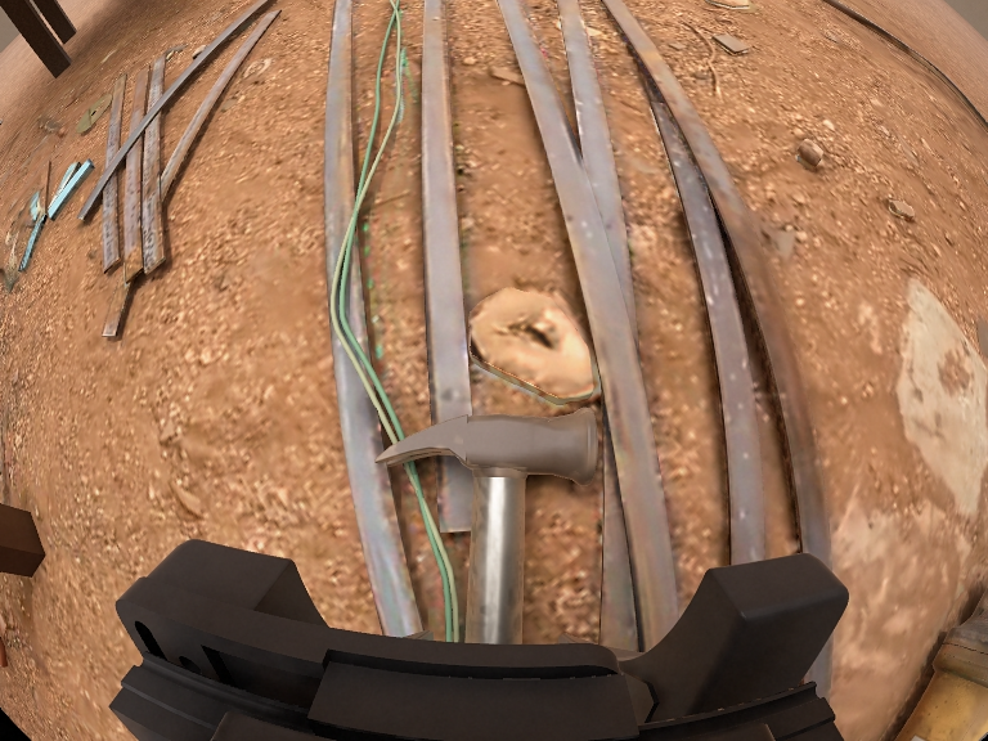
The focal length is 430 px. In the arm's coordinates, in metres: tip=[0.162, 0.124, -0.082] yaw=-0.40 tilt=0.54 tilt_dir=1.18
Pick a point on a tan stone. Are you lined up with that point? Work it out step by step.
Tan stone: at (555, 347)
Where the gripper would land: (496, 640)
Error right in the image ~ 0.023 m
Error up in the image ~ 0.120 m
Image right, in the arm's axes = (cos(yaw), sin(yaw)) = (cos(-0.40), sin(-0.40)) = (0.921, -0.389)
Image up, in the arm's axes = (-sin(yaw), cos(yaw)) = (0.389, 0.921)
Move = error right * image right + error up * image up = 0.023 * (0.921, -0.389) + 0.120 * (0.389, 0.921) = (0.068, 0.102) m
New position = tip + move = (0.162, 0.124) + (0.068, 0.102) = (0.230, 0.226) m
Length of the move = sqrt(0.068**2 + 0.102**2) = 0.123 m
Lined up (within 0.02 m)? 0.123 >= 0.02, so no
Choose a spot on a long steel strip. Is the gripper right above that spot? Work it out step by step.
Long steel strip: at (342, 196)
Where the gripper would land: (496, 640)
Error right in the image ~ -0.091 m
Error up in the image ~ 0.210 m
Image right, in the arm's axes = (cos(yaw), sin(yaw)) = (cos(-0.40), sin(-0.40)) = (0.921, -0.389)
Image up, in the arm's axes = (-sin(yaw), cos(yaw)) = (0.389, 0.921)
Move = error right * image right + error up * image up = -0.091 * (0.921, -0.389) + 0.210 * (0.389, 0.921) = (-0.002, 0.229) m
New position = tip + move = (0.162, 0.124) + (-0.002, 0.229) = (0.160, 0.353) m
Length of the move = sqrt((-0.002)**2 + 0.229**2) = 0.229 m
Lined up (within 0.02 m)? 0.229 >= 0.02, so no
